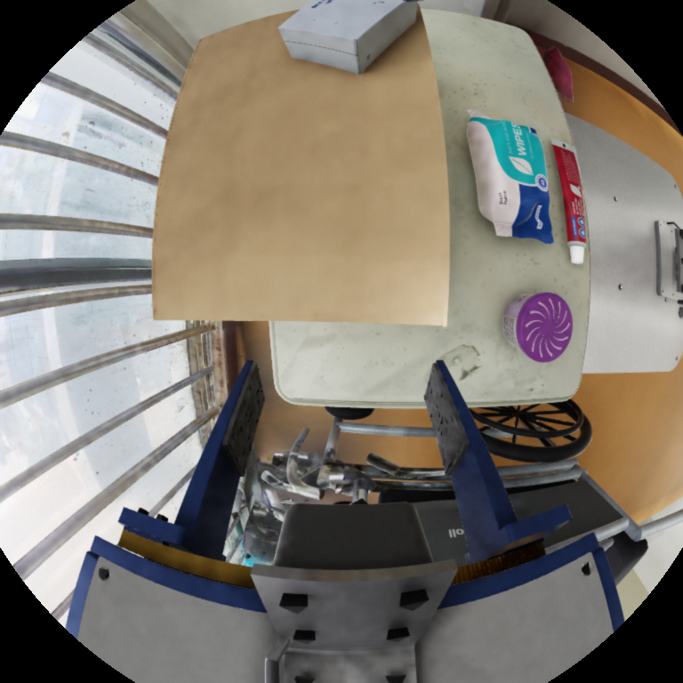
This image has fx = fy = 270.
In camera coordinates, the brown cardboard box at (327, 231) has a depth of 14.3 cm.
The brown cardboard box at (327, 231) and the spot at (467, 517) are 15.2 cm apart.
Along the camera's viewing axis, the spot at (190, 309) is 16.3 cm out.
